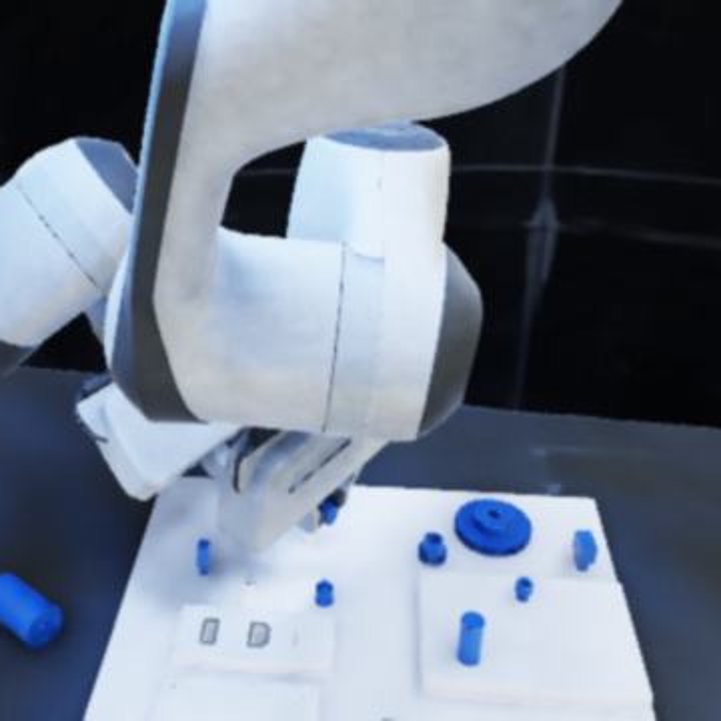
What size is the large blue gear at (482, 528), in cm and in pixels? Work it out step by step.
True size ≈ 6.3 cm
Opposite edges: (455, 528), (532, 528)
Size in pixels = 532 - 455 = 77 px
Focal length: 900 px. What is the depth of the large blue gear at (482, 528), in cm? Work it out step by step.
Depth = focal length * true size / size in pixels = 900 * 6.3 / 77 = 73.6 cm
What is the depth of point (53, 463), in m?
0.877
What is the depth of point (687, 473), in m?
0.819
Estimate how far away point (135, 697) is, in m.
0.637
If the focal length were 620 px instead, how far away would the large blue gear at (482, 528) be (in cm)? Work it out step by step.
Depth = focal length * true size / size in pixels = 620 * 6.3 / 77 = 50.7 cm
